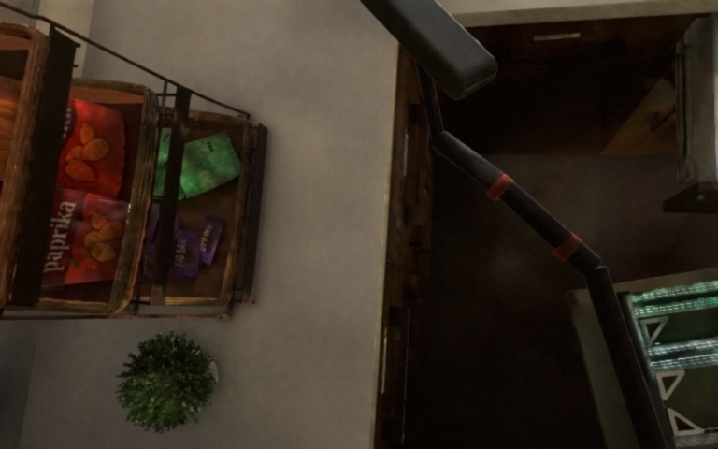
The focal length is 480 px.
what is distance of the point at (702,82) to the camera Approximately 746 millimeters.
What is the depth value of the snack rack at pixel (50,124)? Approximately 498 millimeters.
Now determine: the small potted plant at pixel (190,388) or the dark cabinet at pixel (402,169), which is farther from the camera? The dark cabinet.
